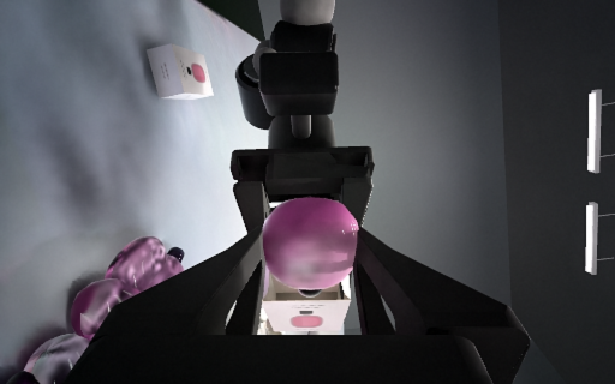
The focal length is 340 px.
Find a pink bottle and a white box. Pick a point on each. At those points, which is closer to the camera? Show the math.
Pink bottle: at (324, 249), depth ≈ 12.2 cm
White box: at (180, 73), depth ≈ 34.2 cm
Depths: 12.2 < 34.2
Closer to the camera: pink bottle
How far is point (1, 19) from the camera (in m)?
0.195
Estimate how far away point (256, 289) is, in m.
0.124
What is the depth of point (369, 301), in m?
0.122
